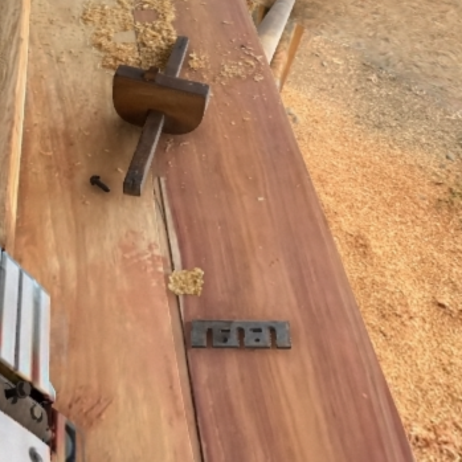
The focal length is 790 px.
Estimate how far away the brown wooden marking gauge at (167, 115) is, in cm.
88.8
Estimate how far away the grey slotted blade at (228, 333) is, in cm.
66.0
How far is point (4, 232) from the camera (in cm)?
64.0
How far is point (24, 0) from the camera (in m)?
0.90
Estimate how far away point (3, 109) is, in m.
0.76
